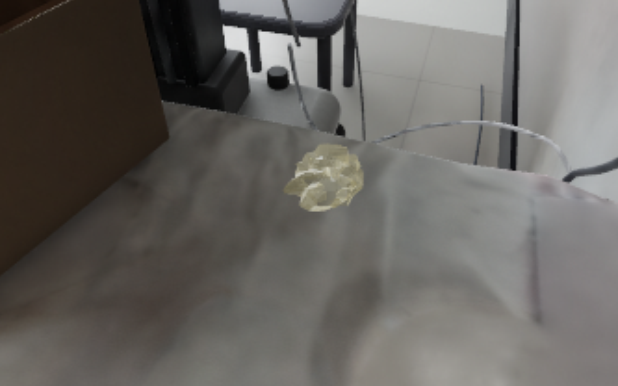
### So how far is the spot at column 444, row 2 from the spot at column 82, row 93? I need it in metres. A rough figure will do.
1.53 m.

### So how far is the spot at column 26, row 218 from the spot at column 99, row 25? I need it in metres. A rough figure will do.
0.13 m.

### So how far is the spot at column 164, row 73 from the spot at column 489, row 19? I need it in metres. A rough figure will do.
1.11 m.

### Of the two, the spot at column 99, row 25 and the spot at column 164, row 73, which one is farther back?
The spot at column 164, row 73.

### From the camera, how far is the spot at column 444, row 2? I need it in metres. A rough figure will do.
1.69 m.

### The spot at column 489, row 19 is how far from the camera? I need it in metres. A rough figure will do.
1.62 m.

### Compute the depth of the spot at column 82, row 93 in camera coordinates. I need it in metres. A rough figure will do.
0.37 m.

